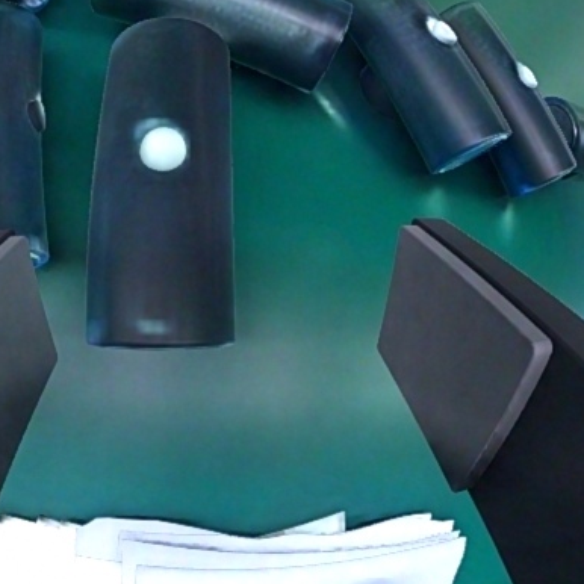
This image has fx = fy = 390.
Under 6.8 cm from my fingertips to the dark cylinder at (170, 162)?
Yes
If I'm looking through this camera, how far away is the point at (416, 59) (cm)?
14 cm
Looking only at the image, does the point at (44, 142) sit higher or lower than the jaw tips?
Higher
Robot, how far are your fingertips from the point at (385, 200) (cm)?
14 cm
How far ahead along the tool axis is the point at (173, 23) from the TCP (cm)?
8 cm
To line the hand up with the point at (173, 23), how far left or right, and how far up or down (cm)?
Left 1 cm / up 6 cm
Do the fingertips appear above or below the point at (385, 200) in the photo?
Below
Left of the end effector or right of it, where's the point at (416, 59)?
Right
